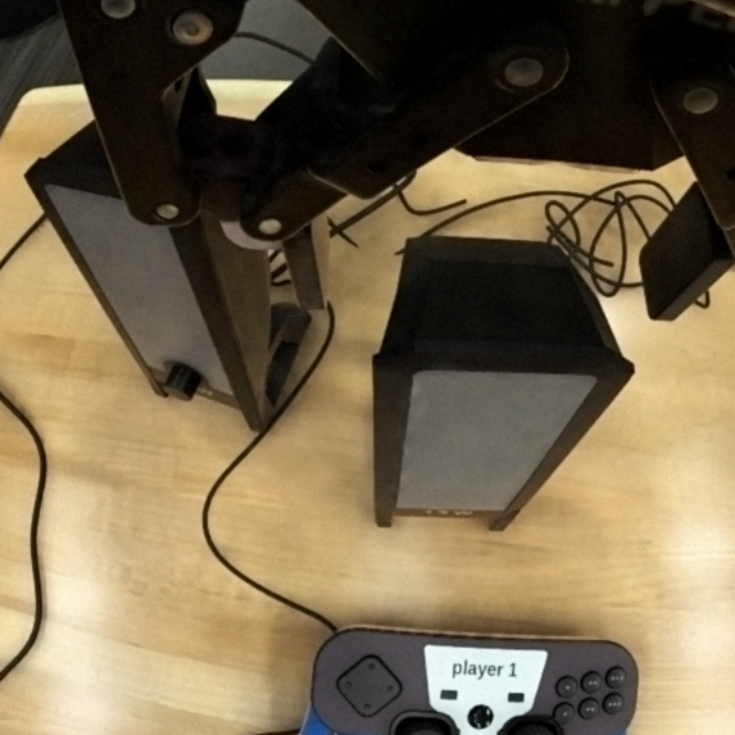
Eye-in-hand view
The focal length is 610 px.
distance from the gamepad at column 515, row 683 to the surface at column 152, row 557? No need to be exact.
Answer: 18 cm
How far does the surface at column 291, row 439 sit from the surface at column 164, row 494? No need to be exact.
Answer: 7 cm
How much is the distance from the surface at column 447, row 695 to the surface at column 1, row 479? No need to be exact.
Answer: 26 cm
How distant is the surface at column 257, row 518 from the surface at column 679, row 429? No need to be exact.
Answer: 23 cm
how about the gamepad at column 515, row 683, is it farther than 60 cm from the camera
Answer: Nope
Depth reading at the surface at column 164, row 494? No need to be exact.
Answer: 29 cm
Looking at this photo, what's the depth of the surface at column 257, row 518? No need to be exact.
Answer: 29 cm
